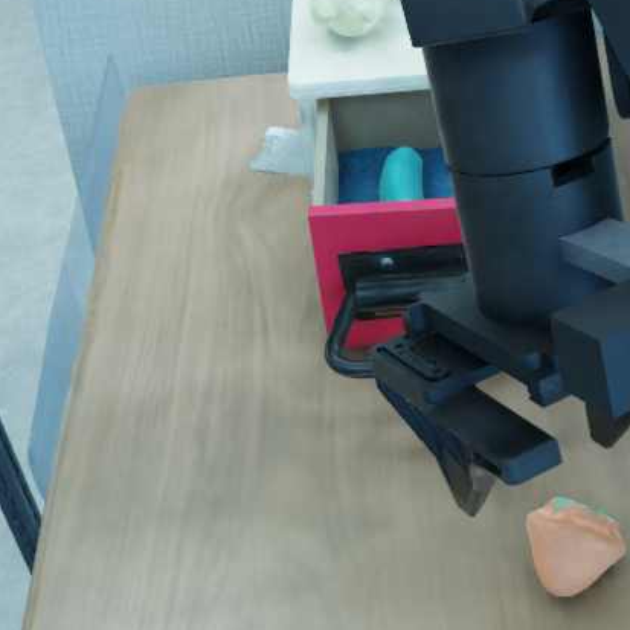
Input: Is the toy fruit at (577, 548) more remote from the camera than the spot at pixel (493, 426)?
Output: yes
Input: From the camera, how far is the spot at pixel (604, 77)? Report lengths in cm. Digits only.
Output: 83.5
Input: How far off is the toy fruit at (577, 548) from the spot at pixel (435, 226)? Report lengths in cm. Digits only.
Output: 17.7
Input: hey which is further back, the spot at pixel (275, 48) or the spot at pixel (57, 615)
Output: spot at pixel (275, 48)
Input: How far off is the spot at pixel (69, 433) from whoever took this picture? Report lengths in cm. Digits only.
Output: 65.0
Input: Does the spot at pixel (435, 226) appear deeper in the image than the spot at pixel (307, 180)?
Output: no
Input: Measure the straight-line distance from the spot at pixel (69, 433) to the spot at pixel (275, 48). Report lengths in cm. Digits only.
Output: 38.5
